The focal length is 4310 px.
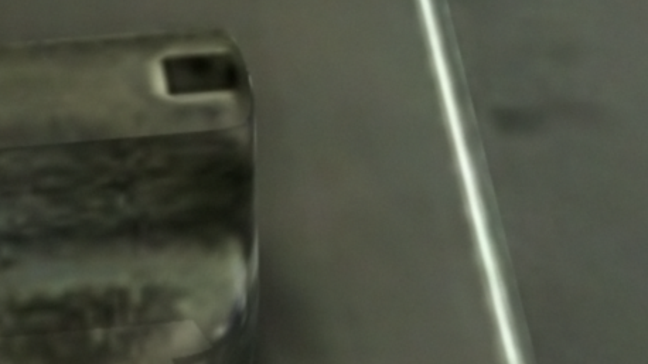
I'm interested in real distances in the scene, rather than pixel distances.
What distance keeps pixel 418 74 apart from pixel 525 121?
0.050ft

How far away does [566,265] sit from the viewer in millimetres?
482

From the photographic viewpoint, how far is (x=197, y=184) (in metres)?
0.428

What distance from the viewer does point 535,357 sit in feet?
1.552

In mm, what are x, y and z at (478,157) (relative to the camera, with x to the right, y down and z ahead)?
(17, -3, 485)

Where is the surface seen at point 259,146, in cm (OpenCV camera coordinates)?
(-0.7, -0.4, 47.9)

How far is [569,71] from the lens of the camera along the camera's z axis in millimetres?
500

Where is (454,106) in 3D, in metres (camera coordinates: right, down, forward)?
(0.015, -0.008, 0.486)

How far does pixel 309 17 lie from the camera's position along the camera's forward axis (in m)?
0.492

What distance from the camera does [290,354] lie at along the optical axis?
46.1 cm

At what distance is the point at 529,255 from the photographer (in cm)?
48.2

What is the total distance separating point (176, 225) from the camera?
431 millimetres

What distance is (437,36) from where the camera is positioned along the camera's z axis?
1.617 feet
